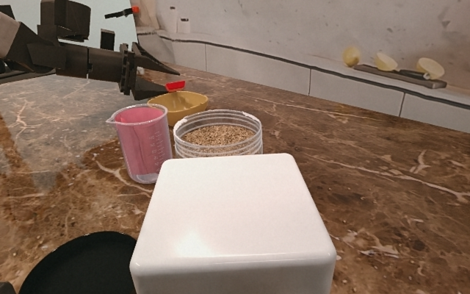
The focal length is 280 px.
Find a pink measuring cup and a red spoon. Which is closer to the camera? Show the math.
Pink measuring cup: pixel (142, 145), depth ≈ 30.6 cm
Red spoon: pixel (181, 84), depth ≈ 43.9 cm
Compare the depths: 30.6 < 43.9
Answer: pink measuring cup
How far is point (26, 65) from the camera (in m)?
0.408
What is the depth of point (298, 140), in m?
0.422
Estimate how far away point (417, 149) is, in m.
0.389
